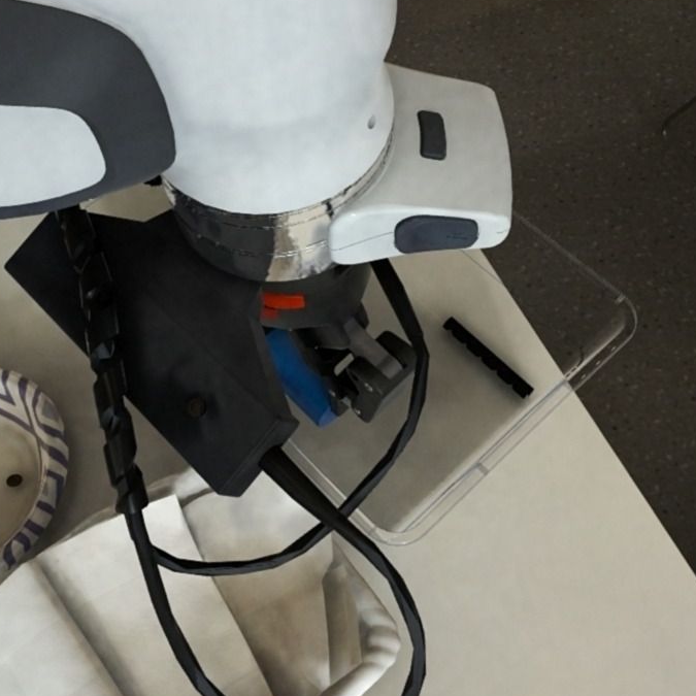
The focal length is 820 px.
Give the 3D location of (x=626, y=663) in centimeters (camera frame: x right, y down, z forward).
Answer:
(15.7, 17.8, 48.5)

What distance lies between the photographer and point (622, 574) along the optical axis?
0.508m

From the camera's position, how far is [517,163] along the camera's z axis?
1.599 meters

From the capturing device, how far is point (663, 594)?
0.504 metres

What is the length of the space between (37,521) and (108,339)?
24.2cm

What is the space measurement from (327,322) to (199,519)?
0.151 meters

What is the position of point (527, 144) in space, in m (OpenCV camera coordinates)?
(0.350, -0.398, 1.621)

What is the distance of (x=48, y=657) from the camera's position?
38.1cm

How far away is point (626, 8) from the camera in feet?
5.928

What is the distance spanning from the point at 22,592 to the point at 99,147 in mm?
259

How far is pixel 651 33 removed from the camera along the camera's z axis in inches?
69.72

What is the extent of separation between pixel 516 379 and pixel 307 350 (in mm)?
204

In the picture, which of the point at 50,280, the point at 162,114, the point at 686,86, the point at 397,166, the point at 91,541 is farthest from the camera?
the point at 686,86

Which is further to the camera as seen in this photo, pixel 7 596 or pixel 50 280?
pixel 7 596

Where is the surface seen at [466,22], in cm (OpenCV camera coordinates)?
(25.7, -71.0, 178.5)

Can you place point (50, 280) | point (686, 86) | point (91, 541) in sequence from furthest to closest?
point (686, 86), point (91, 541), point (50, 280)

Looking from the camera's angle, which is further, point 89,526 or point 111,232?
point 89,526

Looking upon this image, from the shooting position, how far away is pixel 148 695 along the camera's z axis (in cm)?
40.4

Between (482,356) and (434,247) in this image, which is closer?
(434,247)

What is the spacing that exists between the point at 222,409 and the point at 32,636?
0.182m

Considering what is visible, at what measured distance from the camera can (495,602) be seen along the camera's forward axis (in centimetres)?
49.9

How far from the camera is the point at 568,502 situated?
0.528m

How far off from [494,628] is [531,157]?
1.265 metres
